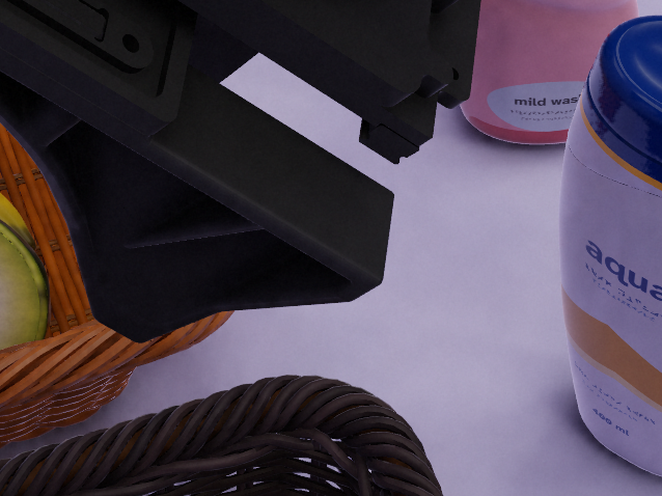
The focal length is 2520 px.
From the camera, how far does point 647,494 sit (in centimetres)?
70.6

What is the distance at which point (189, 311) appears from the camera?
1.586 ft

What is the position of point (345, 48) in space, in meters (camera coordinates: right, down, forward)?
(0.002, -0.033, 0.419)

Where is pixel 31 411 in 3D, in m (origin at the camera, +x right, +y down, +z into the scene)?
(-0.084, 0.046, 0.704)

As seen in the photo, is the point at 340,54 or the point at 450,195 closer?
the point at 340,54

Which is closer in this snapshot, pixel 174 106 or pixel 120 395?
pixel 174 106

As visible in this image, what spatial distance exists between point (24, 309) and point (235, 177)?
11.34 inches

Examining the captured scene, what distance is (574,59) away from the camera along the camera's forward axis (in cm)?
74.6

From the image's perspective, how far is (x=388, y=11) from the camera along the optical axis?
43.0 centimetres

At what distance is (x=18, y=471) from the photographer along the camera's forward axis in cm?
60.3

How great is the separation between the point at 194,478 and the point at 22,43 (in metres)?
0.24

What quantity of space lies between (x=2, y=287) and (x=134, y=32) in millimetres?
299

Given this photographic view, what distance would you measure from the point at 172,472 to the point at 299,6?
218 mm

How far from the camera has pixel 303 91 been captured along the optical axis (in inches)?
31.46

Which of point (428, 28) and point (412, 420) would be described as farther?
point (412, 420)

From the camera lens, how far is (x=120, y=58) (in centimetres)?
40.8

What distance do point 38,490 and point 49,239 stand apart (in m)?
0.17

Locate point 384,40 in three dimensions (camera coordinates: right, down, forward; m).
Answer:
(0.009, -0.035, 0.426)

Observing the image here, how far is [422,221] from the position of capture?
767 millimetres

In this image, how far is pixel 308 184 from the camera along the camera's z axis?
17.12 inches

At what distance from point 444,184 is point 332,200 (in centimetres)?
33.9

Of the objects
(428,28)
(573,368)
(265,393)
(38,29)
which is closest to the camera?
(38,29)

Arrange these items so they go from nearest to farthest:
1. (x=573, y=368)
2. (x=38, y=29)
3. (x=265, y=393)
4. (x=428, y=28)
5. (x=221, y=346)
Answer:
(x=38, y=29), (x=428, y=28), (x=265, y=393), (x=573, y=368), (x=221, y=346)
